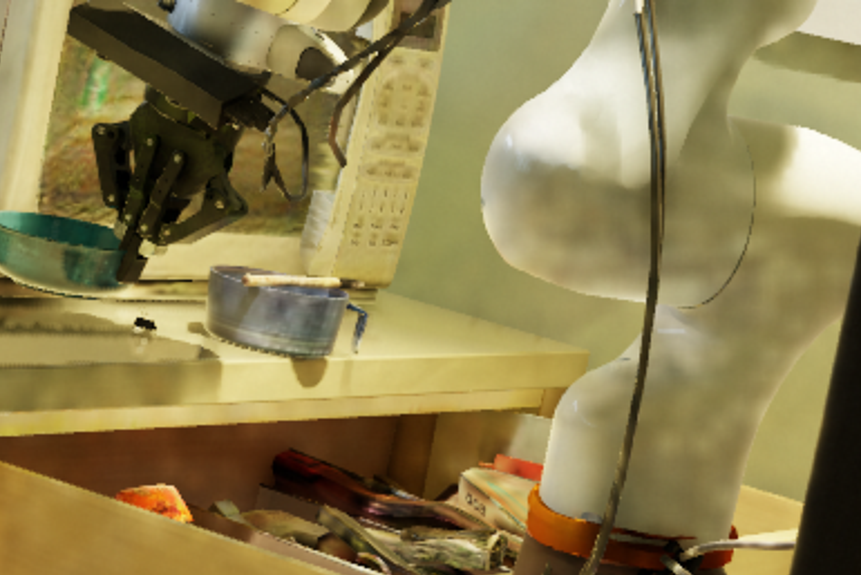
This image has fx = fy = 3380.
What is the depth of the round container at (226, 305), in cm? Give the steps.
True size ≈ 12.6 cm
Opposite edges: (206, 299), (364, 331)
Apparent size = √((364 − 206)² + (331 − 299)²) = 161 px
Depth = focal length × true size ÷ apparent size = 3380 × 12.6 ÷ 161 = 264.5 cm
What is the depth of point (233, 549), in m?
2.183
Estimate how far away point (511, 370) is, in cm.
285.4
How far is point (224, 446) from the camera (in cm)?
276.6
